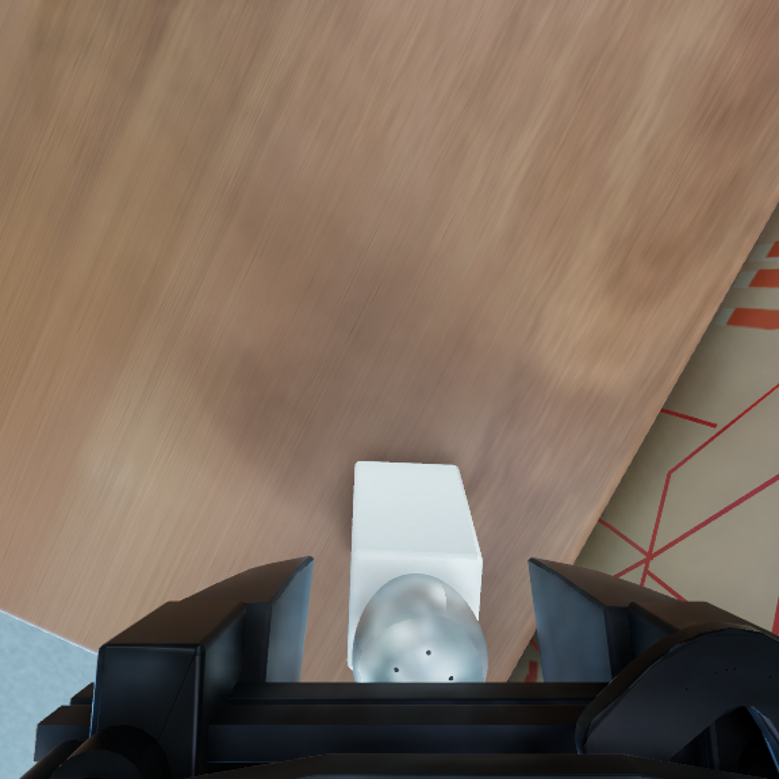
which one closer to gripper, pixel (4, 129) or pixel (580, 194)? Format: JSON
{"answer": "pixel (580, 194)"}
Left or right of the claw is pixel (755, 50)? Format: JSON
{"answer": "right"}
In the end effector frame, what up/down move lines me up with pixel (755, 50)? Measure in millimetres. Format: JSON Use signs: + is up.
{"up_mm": 157}
